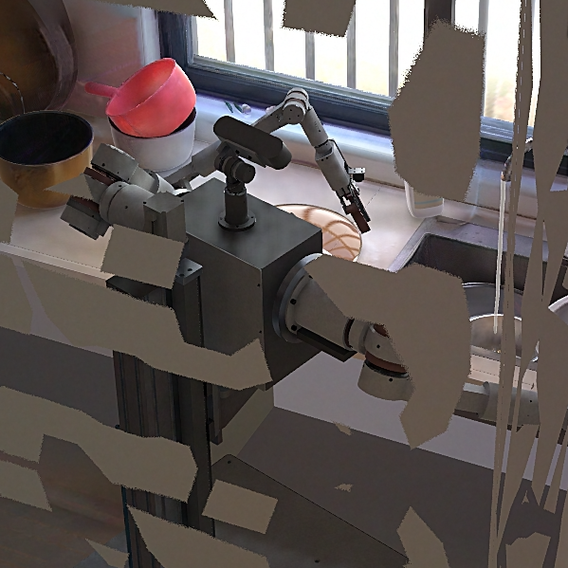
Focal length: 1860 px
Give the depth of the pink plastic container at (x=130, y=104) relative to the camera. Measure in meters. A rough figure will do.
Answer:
About 4.4 meters.
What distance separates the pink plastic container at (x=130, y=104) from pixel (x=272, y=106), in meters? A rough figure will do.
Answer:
About 0.3 meters.
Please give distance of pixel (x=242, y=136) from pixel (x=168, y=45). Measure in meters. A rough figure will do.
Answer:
About 1.3 meters.
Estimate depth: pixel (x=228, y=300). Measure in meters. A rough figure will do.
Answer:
About 3.3 meters.
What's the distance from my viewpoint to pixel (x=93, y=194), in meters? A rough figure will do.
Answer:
About 3.6 meters.
